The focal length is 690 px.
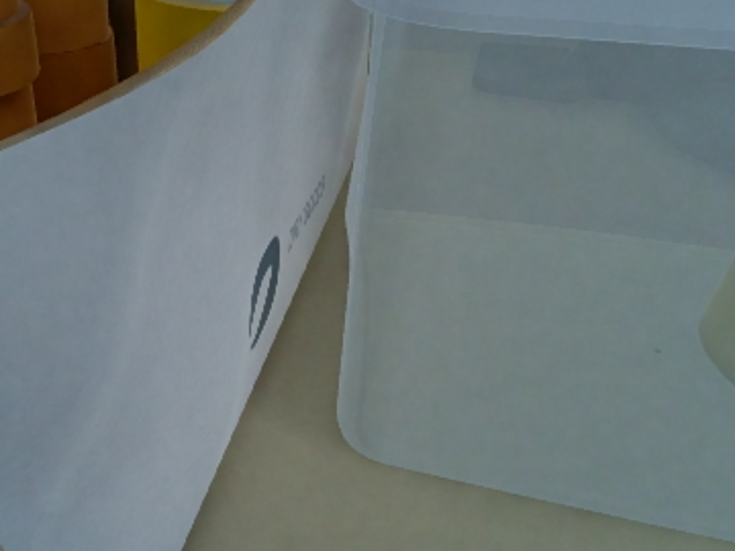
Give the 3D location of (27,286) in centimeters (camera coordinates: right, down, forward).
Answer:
(-5.6, 0.2, 10.3)

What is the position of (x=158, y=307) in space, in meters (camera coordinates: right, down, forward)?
(-0.058, 0.009, 0.179)

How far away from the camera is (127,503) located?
0.196 m

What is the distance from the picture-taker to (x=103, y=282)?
0.391 feet

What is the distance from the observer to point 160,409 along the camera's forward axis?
19.2 centimetres

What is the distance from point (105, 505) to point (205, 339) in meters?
0.057

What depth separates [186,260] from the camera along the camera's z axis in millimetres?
195

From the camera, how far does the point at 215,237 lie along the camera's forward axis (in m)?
0.211

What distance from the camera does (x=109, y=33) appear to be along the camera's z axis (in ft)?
1.560

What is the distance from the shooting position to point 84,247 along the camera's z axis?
4.37 inches

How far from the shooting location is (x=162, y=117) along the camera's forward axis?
12.9 centimetres

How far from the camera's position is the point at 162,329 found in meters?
0.184

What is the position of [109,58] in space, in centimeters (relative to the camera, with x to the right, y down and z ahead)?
(-18.8, -15.7, 47.0)

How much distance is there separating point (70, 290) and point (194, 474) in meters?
0.132

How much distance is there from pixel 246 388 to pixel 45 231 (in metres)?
0.189
